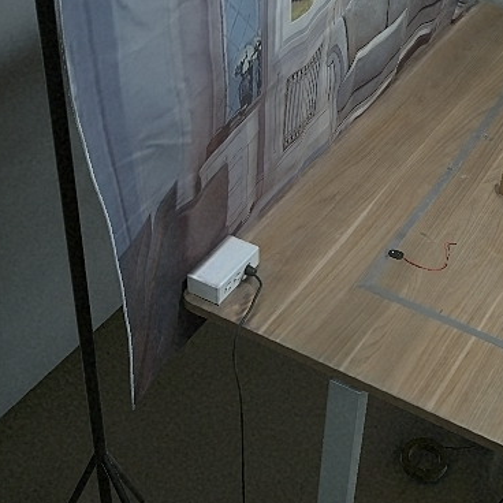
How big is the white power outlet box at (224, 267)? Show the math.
True span ≈ 14.7 cm
Edges: (197, 295), (249, 243)
Apparent span = √((249 − 197)² + (295 − 243)²) = 74 px
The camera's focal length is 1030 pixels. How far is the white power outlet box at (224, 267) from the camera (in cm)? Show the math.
Depth = focal length × true span ÷ apparent span = 1030 × 14.7 ÷ 74 = 204.6 cm
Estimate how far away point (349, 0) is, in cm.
214.4
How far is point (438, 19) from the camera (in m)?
2.740
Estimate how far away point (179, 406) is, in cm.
282.8
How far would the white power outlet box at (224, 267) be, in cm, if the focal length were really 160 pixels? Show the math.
Depth = focal length × true span ÷ apparent span = 160 × 14.7 ÷ 74 = 31.8 cm
